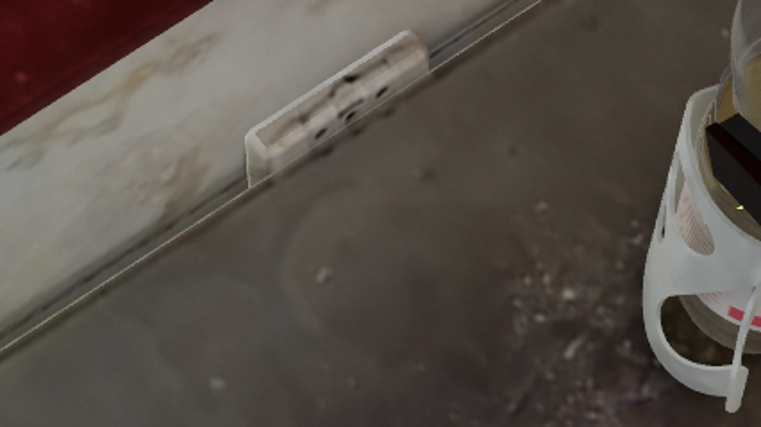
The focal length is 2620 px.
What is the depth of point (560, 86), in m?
1.042
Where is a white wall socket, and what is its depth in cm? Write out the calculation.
Position in the image: (384, 77)
Opposite edges: (246, 160), (425, 45)
Apparent size = sqrt((425 - 246)^2 + (160 - 45)^2) = 213 px
True size ≈ 8.4 cm
Distance = focal length * true size / apparent size = 2620 * 8.4 / 213 = 103.3 cm
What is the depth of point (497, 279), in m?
1.001
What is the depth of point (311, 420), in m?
0.973
